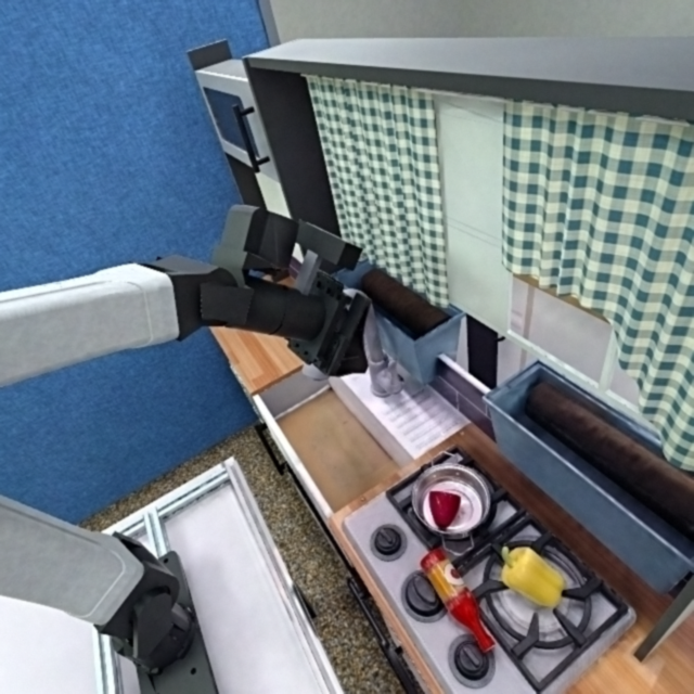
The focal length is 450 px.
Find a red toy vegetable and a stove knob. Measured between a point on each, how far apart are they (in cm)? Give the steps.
Red toy vegetable: pixel (438, 500), depth ~ 55.8 cm
Stove knob: pixel (466, 658), depth ~ 46.9 cm
Gap across the image ~ 13.6 cm
Depth gap = 55.8 - 46.9 = 8.9 cm
Total distance = sqrt(gap across the image**2 + depth gap**2) = sqrt(13.6**2 + 8.9**2) = 16.3 cm
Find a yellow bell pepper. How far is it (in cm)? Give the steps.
Pixel: (545, 590)
Opposite edges: (520, 592), (541, 558)
Apparent size = sqrt((541 - 520)**2 + (592 - 558)**2) = 40 px
Actual size ~ 4.3 cm
Distance = focal length * actual size / apparent size = 450 * 4.3 / 40 = 48.4 cm
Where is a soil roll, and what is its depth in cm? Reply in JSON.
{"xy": [653, 490], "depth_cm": 44.5}
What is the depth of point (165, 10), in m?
0.85
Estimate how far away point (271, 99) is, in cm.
63.2
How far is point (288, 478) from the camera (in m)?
1.34
